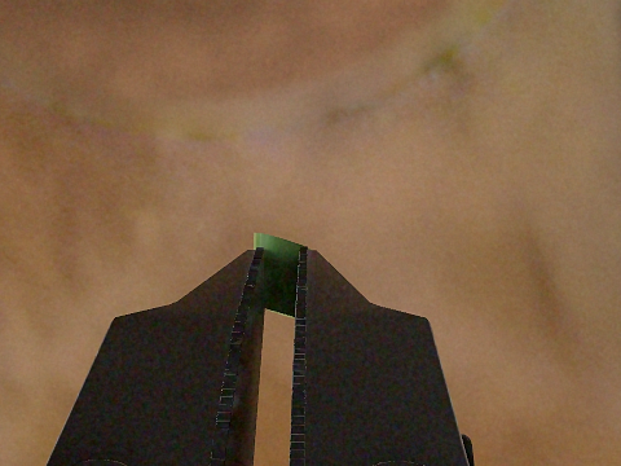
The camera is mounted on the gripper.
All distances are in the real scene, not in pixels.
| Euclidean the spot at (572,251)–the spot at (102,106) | 11.3 centimeters |
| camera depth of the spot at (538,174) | 19.6 centimeters |
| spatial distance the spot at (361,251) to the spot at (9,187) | 8.2 centimeters |
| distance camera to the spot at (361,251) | 19.4 centimeters |
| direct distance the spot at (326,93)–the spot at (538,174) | 5.2 centimeters |
